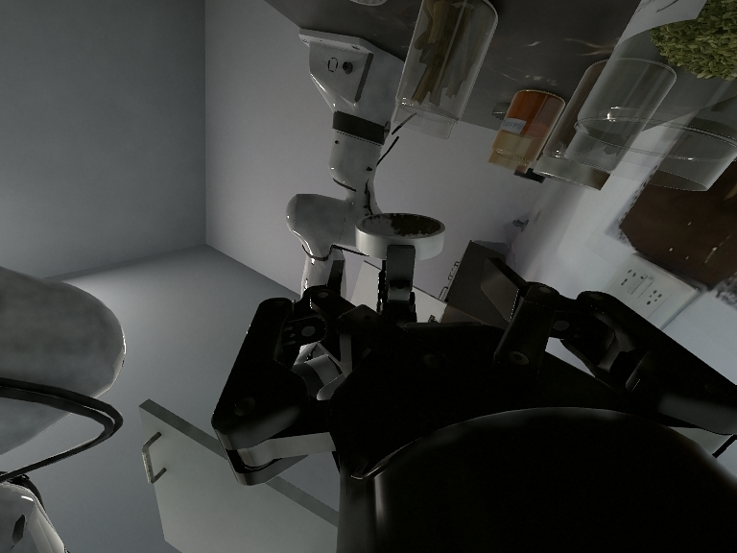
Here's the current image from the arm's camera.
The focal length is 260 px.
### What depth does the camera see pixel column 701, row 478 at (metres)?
0.032 m

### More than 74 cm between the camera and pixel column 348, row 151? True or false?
false

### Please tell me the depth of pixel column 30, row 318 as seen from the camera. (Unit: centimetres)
15.3 cm

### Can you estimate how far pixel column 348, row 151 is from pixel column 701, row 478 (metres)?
0.577 m

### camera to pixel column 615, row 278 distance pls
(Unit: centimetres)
60.3 cm

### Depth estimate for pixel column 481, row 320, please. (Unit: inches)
45.4 in

